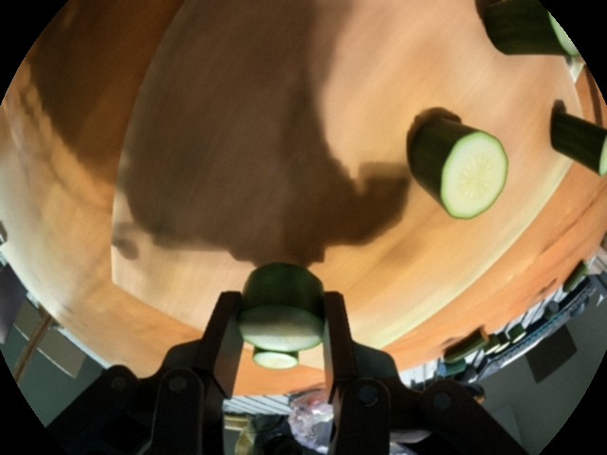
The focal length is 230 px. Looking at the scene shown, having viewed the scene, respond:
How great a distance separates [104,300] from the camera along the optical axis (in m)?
0.180

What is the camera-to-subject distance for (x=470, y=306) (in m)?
0.178

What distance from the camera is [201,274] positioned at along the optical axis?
4.89 inches

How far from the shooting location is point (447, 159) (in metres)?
0.060

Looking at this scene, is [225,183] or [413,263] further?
[413,263]

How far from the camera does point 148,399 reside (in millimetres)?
38

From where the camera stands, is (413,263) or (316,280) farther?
(413,263)

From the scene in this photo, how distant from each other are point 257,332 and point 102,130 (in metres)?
0.142

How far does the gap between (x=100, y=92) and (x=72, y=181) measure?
77 millimetres

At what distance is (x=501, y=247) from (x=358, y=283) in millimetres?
109

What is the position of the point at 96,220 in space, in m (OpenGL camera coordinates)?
(-0.160, 0.005, -0.122)

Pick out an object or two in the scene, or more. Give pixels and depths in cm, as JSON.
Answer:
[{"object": "green cucumber", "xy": [483, 338], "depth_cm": 19.5}]

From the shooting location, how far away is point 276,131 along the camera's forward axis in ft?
0.268

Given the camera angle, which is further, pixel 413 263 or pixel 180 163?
pixel 413 263

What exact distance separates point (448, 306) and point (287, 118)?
0.679 feet

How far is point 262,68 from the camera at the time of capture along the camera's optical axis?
0.222 feet

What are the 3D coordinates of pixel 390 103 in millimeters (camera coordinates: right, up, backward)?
(34, 48, -74)

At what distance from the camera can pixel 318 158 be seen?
88mm
